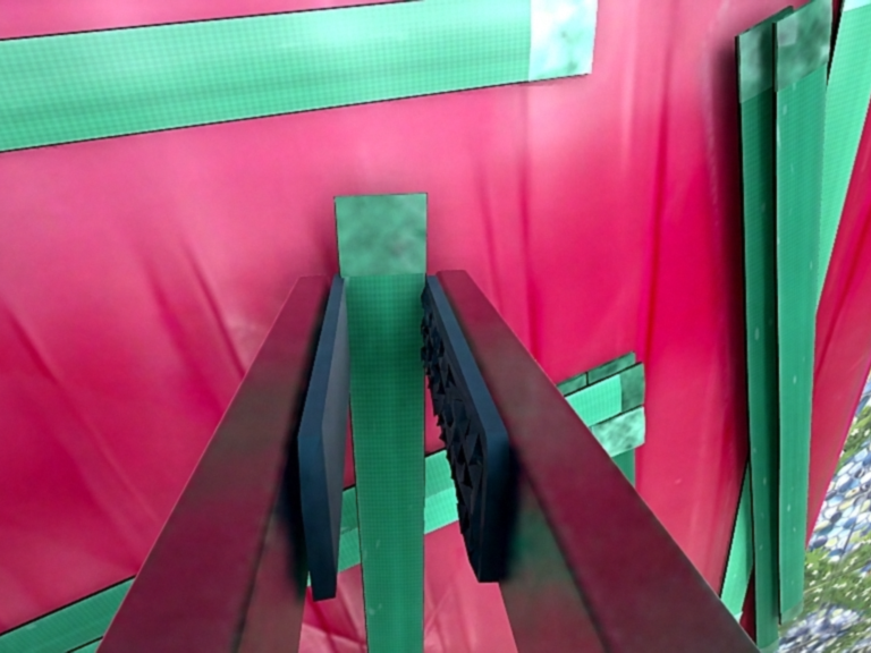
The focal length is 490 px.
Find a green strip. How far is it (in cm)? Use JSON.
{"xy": [388, 426], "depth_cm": 10.3}
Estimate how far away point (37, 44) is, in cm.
7.6
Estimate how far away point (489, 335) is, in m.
0.064
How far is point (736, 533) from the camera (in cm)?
20.4
